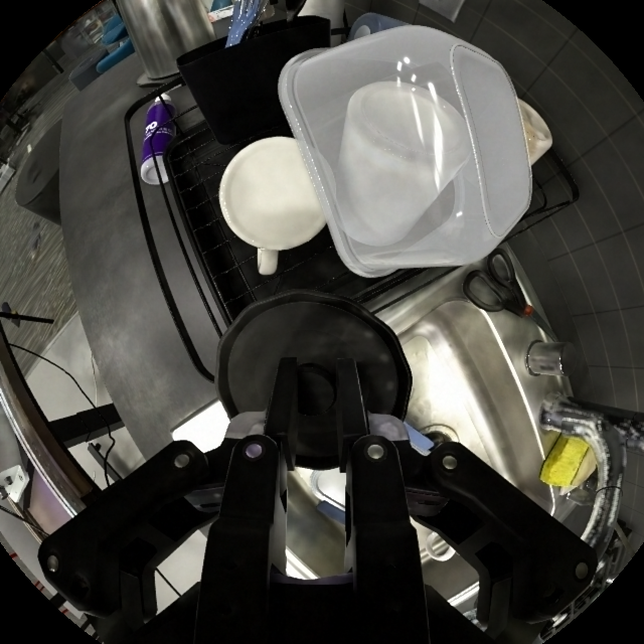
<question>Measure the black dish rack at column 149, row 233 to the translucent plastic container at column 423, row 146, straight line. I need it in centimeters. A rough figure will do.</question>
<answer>I'd say 18 cm.</answer>
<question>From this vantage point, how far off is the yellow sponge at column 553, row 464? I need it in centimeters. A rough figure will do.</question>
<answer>About 25 cm.</answer>
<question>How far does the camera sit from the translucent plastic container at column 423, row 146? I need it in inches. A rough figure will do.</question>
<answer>Its depth is about 4 in.</answer>
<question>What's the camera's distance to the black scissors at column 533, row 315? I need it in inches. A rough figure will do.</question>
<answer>11 in from the camera.</answer>
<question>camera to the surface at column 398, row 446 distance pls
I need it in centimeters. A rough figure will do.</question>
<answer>Estimated at 7 cm.</answer>
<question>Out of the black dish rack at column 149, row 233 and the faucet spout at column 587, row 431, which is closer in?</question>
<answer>The nearer one is the black dish rack.</answer>
